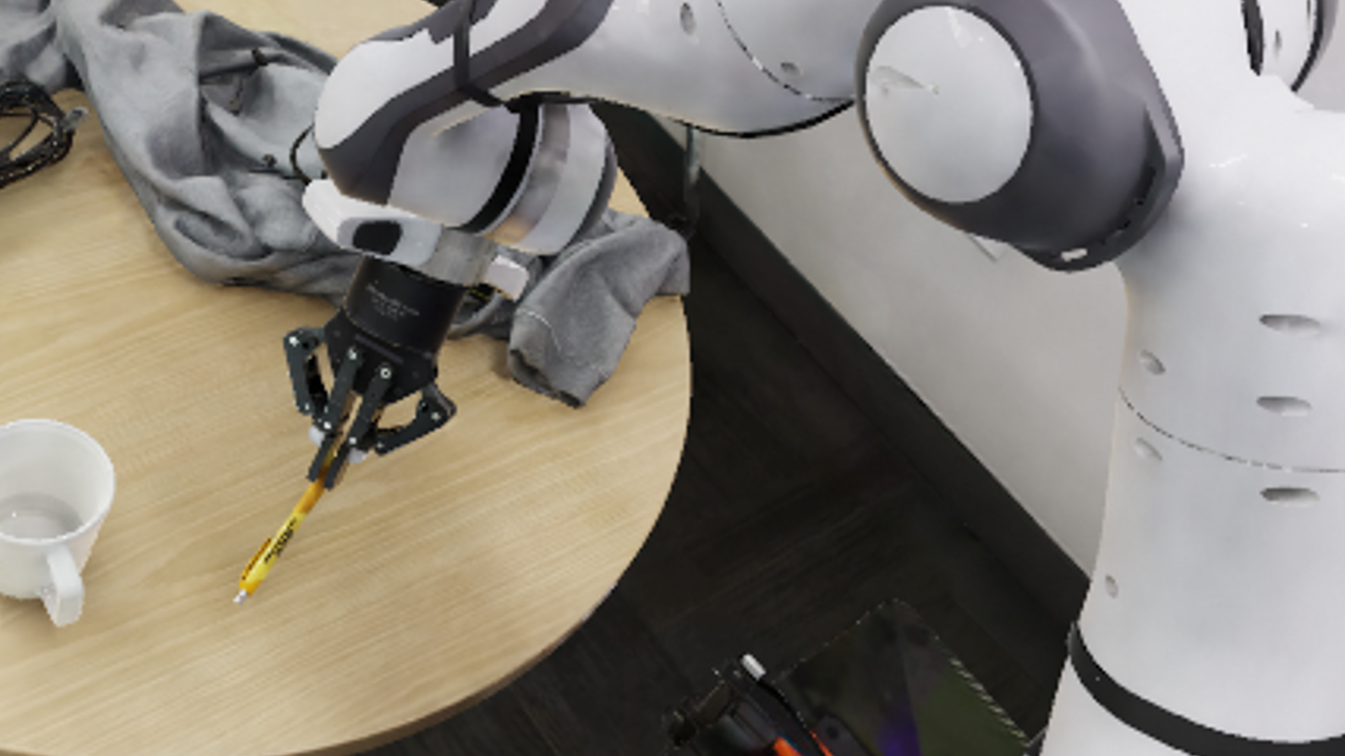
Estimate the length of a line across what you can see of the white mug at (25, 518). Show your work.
True span ≈ 11.6 cm
Edges: (4, 595), (53, 422)
Span in pixels = √((53 − 4)² + (595 − 422)²) = 180 px
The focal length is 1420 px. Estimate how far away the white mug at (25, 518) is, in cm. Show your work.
Distance = focal length × true span / span in pixels = 1420 × 11.6 / 180 = 91.5 cm
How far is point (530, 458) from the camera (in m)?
1.158
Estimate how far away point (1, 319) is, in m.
1.080
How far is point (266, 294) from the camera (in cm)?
118.1
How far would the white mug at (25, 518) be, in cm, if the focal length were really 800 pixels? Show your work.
Distance = focal length × true span / span in pixels = 800 × 11.6 / 180 = 51.6 cm
